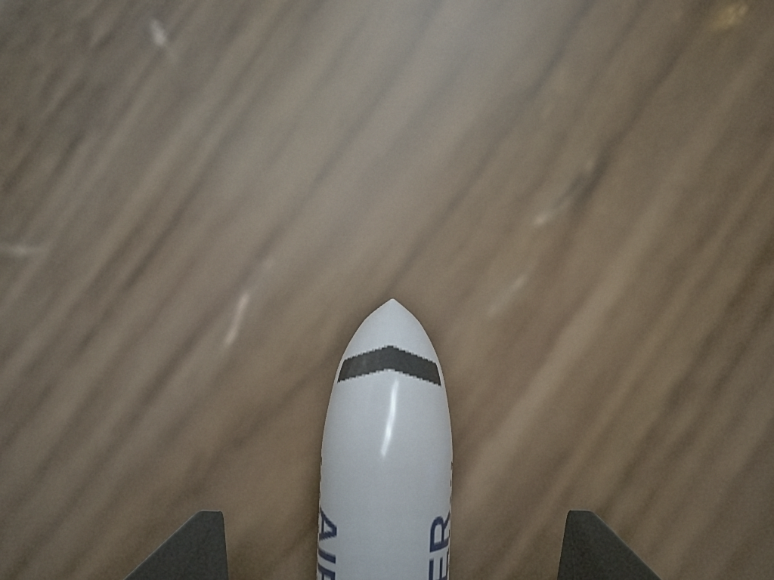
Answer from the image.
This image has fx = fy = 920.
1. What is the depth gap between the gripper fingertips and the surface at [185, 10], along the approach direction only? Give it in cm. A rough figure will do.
6 centimetres from the fingertips.
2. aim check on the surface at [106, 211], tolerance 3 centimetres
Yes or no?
No.
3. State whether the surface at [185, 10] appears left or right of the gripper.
Pretty sure it's left.
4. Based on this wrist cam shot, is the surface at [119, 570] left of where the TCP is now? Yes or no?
Yes.
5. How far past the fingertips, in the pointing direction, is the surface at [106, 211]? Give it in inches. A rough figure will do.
Still 2 inches.
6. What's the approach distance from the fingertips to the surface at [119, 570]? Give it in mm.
19 millimetres forward.
